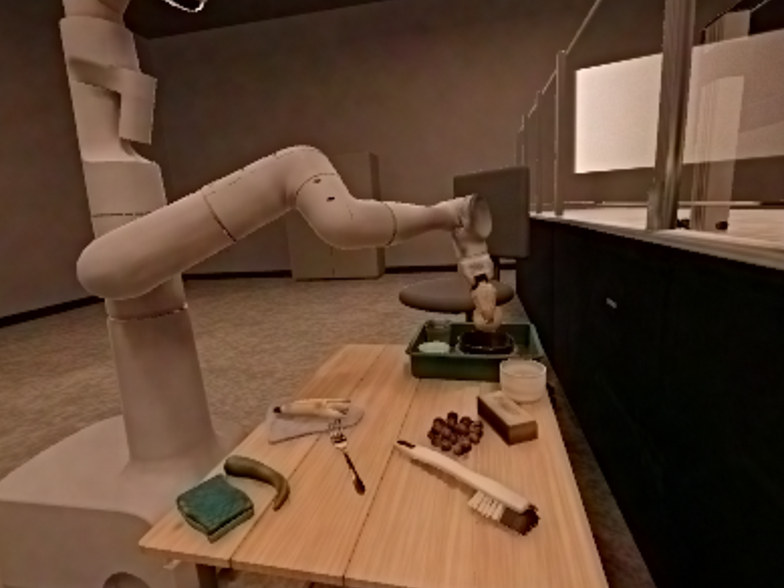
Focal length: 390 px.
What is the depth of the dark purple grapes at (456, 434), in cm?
68.1
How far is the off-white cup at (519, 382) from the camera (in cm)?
78.8
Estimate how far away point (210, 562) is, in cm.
50.1
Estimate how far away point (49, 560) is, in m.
0.852
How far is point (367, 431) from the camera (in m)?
0.762
